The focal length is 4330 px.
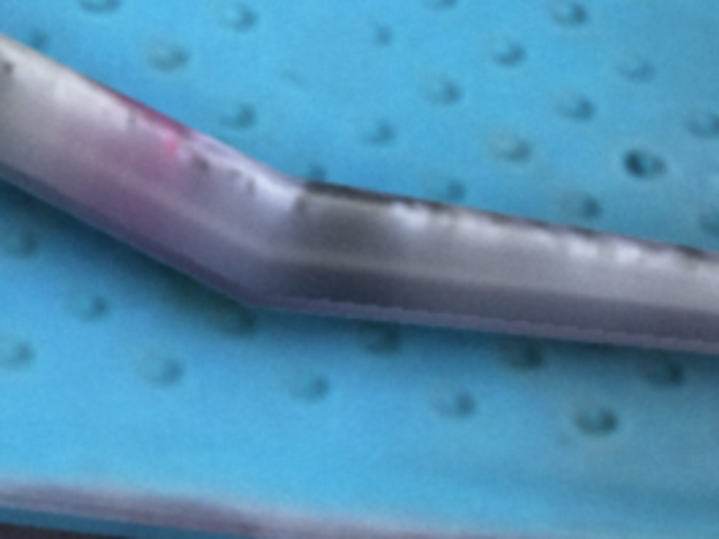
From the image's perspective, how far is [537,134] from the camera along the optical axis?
12.53 inches

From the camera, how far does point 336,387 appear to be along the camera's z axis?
29.7 centimetres

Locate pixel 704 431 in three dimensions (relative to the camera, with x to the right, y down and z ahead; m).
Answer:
(0.024, 0.011, 0.301)

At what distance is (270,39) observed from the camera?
320 millimetres

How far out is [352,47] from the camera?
0.321 metres

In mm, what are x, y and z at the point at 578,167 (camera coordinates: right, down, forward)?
(16, -7, 317)

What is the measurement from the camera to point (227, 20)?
32.0cm

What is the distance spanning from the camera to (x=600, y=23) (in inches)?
12.92

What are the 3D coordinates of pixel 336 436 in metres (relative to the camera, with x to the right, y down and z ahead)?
(-0.002, 0.011, 0.294)

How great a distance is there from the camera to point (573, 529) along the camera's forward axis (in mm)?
292

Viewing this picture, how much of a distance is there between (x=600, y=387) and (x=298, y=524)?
2.7cm

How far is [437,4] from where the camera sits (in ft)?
1.070

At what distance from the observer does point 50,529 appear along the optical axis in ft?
0.947
